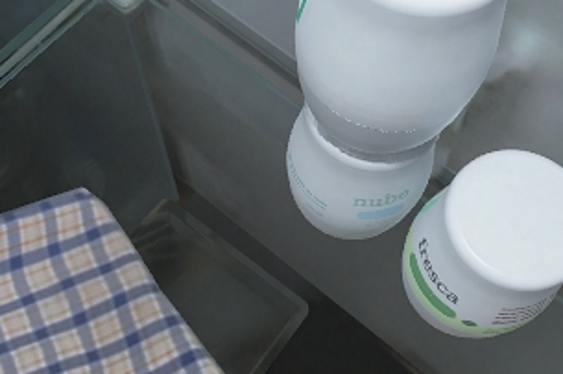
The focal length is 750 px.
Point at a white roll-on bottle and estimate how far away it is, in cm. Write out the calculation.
Position in the image: (460, 247)
Edges: (444, 188), (553, 297)
Size in pixels = √((553 − 444)² + (297 − 188)²) = 154 px
Physical size ≈ 5.0 cm
Distance = focal length × physical size ÷ size in pixels = 750 × 5.0 ÷ 154 = 24.4 cm
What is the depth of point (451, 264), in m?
0.235
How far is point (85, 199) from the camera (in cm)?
30.1
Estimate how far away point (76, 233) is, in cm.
29.7
